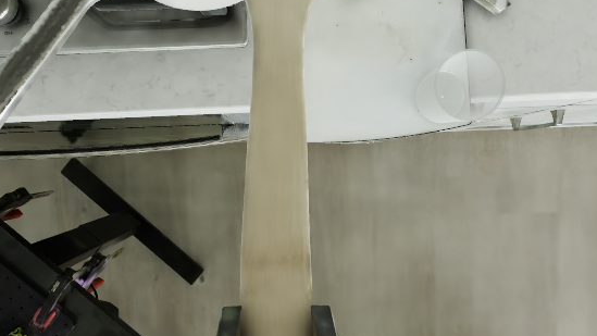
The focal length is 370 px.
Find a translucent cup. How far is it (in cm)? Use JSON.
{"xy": [473, 88], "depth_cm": 41.0}
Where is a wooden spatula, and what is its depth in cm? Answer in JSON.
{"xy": [277, 305], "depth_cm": 13.3}
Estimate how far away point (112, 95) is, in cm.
43.5
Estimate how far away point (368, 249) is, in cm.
139.0
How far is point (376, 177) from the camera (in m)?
1.378
